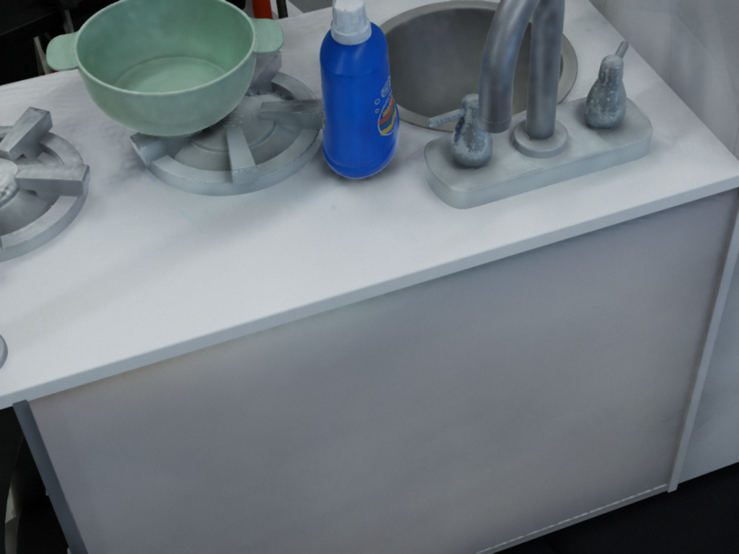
Q1. How far away does the tap knob at <609, 94> sit from the point where this was shot?
A1. 78.0 cm

Q2. What distance separates the blue bottle at <358, 127> from the camera?
A2. 75.4 cm

Q3. What's the range from the camera to the light green bowl at <160, 70>?
A3. 82.8 cm

Q4. Where along the depth axis is the tap spout at <541, 69>, counting from the camera?
A4. 74.3 cm

Q5. Measure the blue bottle at <358, 127> to the light green bowl at <160, 70>, straight line.
A5. 16.5 cm

Q6. the depth at the spot at pixel <644, 338>?
A6. 88.8 cm

Q7. between the spot at pixel <539, 505> and the spot at pixel <408, 418> which is further from camera
A7. The spot at pixel <539, 505>

Q8. The spot at pixel <375, 350> is how far from the camera?
A8. 78.3 cm

